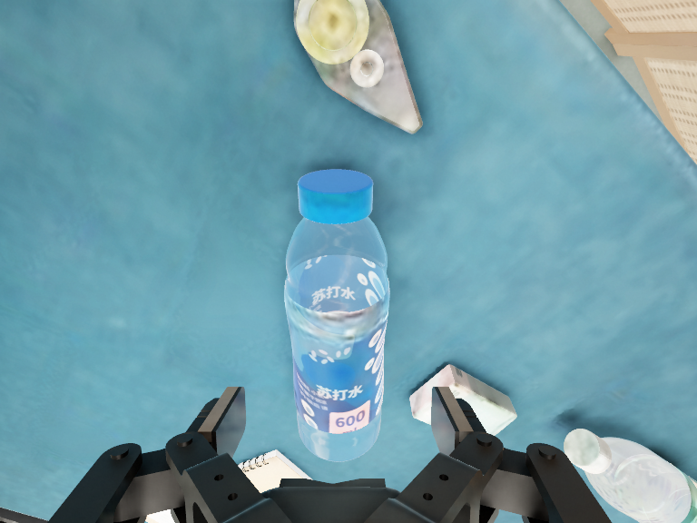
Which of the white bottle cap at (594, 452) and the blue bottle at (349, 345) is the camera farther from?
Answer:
The white bottle cap is the more distant one.
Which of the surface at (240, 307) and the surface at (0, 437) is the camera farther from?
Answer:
The surface at (0, 437) is the more distant one.
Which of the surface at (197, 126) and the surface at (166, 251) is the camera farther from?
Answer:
The surface at (166, 251) is the more distant one.
